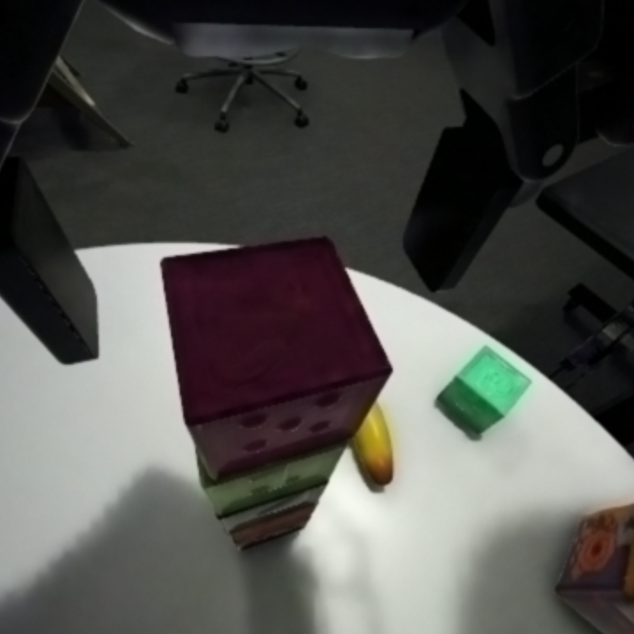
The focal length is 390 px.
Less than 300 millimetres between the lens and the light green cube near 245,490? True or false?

true

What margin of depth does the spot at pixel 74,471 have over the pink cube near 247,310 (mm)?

about 212 millimetres

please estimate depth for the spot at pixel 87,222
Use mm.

about 1488 millimetres

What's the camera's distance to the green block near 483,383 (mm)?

about 354 millimetres

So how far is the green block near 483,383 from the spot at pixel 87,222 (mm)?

about 1570 millimetres

